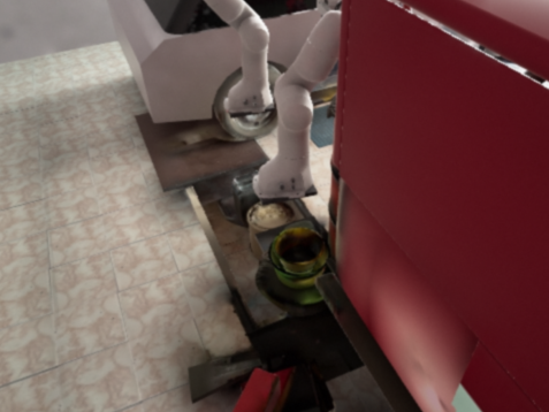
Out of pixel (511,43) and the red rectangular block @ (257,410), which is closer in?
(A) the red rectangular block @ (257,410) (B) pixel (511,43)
(B)
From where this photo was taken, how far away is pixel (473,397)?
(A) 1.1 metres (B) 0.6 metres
(A)
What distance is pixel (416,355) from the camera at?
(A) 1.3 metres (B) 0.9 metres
(A)
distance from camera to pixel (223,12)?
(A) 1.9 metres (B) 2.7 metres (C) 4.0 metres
(A)
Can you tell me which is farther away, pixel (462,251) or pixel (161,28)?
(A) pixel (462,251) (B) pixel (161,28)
(B)
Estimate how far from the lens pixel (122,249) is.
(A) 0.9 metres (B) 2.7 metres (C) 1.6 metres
(B)
